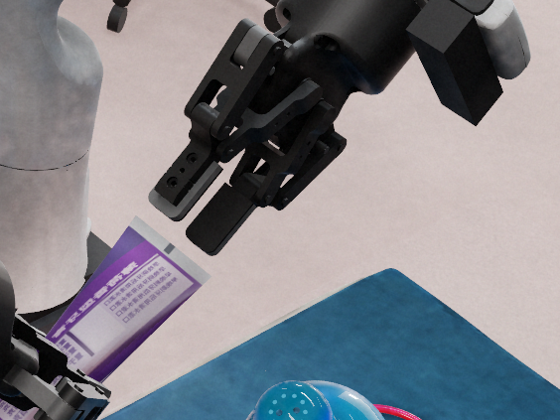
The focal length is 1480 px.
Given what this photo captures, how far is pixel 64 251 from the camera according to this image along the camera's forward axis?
1261mm

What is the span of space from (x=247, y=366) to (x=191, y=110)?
57.3cm

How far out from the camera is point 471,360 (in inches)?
53.84

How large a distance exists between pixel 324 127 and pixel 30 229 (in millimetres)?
477

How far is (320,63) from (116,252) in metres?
0.15

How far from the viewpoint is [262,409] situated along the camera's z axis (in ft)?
2.89

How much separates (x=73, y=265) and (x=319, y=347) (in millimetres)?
232

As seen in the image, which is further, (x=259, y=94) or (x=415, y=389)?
(x=415, y=389)

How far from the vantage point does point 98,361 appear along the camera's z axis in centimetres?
77.8

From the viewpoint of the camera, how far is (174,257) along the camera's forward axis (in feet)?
2.62

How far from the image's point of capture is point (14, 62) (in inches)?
44.01

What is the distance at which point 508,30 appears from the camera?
75.5cm

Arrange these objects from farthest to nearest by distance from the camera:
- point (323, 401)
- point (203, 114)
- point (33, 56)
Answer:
point (33, 56), point (323, 401), point (203, 114)

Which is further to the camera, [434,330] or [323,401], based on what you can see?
[434,330]

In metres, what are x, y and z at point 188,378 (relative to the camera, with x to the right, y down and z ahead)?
(-0.078, 0.144, 1.268)

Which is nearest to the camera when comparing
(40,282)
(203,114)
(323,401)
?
(203,114)

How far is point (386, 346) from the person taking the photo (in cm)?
135.8

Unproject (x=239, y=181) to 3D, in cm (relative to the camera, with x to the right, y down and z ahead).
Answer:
(-2.2, -1.6, 82.5)

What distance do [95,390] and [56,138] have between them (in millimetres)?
480

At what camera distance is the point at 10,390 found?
681 mm

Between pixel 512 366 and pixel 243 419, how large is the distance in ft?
0.92

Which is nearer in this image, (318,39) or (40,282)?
(318,39)

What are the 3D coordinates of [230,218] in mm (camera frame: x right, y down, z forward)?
(-27, 5, 816)
